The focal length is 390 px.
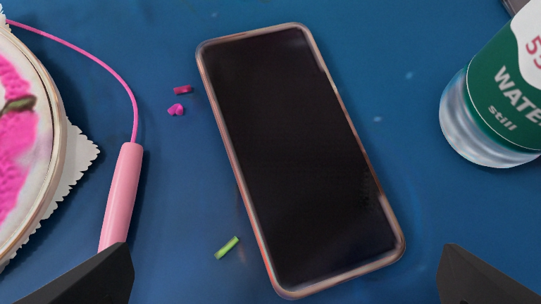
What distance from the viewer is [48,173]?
0.196m

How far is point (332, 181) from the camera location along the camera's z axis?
222 millimetres

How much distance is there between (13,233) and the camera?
0.616ft

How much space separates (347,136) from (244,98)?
67 millimetres

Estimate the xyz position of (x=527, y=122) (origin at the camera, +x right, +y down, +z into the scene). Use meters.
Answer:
(0.126, -0.015, 0.190)

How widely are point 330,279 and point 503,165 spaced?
0.124 metres

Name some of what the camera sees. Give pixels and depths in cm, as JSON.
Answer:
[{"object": "green yarn snippet", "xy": [225, 250], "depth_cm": 20.7}, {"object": "black smartphone", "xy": [284, 136], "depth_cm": 22.8}, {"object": "pink yarn strand", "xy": [37, 31], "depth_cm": 24.2}, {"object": "pink punch needle", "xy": [125, 177], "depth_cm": 20.6}]

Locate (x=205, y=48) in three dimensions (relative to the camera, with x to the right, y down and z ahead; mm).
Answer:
(-41, -65, 244)

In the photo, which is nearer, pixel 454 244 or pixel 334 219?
pixel 454 244

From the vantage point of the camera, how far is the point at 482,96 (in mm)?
204

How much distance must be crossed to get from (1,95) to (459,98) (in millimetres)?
251

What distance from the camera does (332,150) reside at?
0.751ft

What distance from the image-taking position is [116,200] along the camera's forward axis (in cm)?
20.0

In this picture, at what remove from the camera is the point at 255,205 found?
0.695 feet

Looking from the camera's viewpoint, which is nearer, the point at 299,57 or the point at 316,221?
the point at 316,221

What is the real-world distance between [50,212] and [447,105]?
0.232 m

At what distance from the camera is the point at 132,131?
22.0cm

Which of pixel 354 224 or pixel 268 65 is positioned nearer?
pixel 354 224
